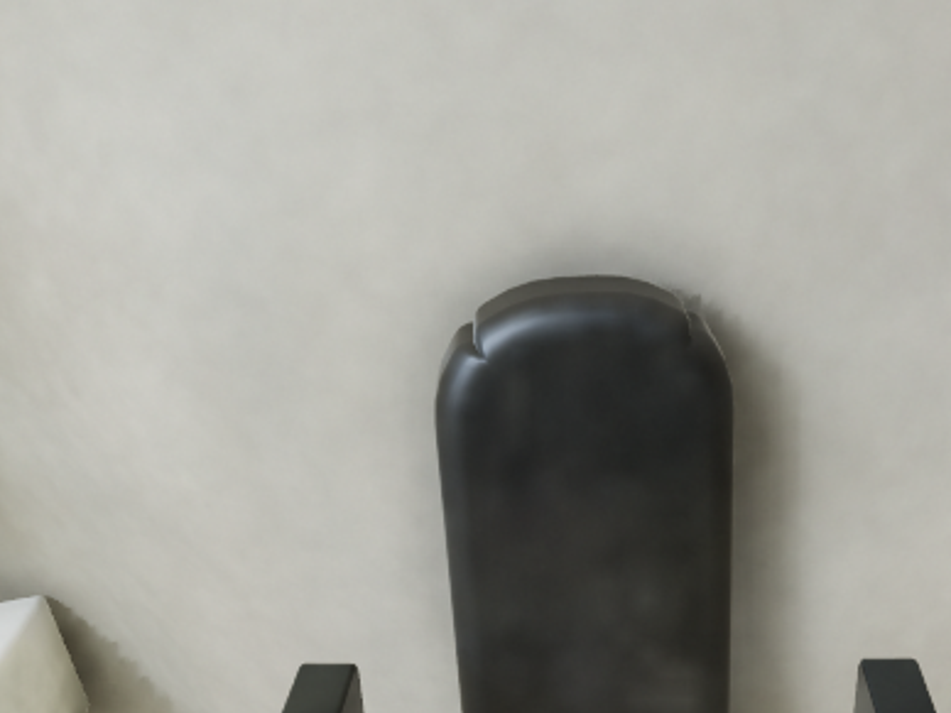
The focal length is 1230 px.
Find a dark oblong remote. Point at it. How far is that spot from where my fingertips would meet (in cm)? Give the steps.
Where the fingertips would meet: pixel (612, 689), depth: about 16.4 cm
Dark oblong remote: pixel (589, 376), depth: about 15.2 cm
Forward = object depth - fingertip depth = 15.2 - 16.4 = -1.2 cm
Right of the fingertips: about -0.3 cm
Down from the fingertips: about -4.2 cm
Total distance = sqrt(forward^2 + right^2 + down^2) = sqrt((-1.2)^2 + (-0.3)^2 + (-4.2)^2) = 4.4 cm
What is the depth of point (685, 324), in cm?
15.2
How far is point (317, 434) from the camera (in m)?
0.179
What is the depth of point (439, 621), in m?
0.193
